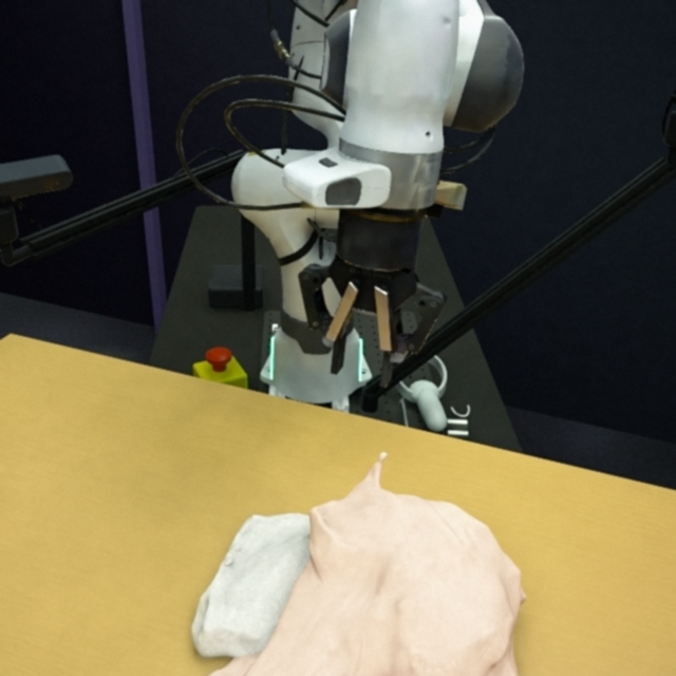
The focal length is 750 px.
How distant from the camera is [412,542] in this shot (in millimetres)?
725

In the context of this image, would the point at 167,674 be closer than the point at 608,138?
Yes

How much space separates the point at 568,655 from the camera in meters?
0.759

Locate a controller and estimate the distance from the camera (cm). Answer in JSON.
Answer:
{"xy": [428, 410], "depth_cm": 119.6}

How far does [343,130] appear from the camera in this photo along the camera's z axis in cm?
62.3

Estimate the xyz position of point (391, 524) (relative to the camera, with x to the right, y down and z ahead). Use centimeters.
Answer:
(5.3, 18.5, 74.3)

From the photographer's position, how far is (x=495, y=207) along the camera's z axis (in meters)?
2.513

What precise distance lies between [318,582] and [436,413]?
49.7 centimetres

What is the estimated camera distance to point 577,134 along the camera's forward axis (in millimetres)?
2317

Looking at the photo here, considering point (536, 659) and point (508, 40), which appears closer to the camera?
point (508, 40)

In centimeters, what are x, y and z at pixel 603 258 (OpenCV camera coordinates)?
(87.6, -26.3, 246.9)

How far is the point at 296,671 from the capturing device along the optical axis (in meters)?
0.682

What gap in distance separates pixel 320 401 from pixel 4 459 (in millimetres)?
469

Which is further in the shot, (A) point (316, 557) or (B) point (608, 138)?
(B) point (608, 138)

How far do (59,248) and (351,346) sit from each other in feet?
1.513

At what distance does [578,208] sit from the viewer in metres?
2.422

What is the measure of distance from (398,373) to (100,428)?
18.23 inches

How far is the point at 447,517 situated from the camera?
29.40 inches
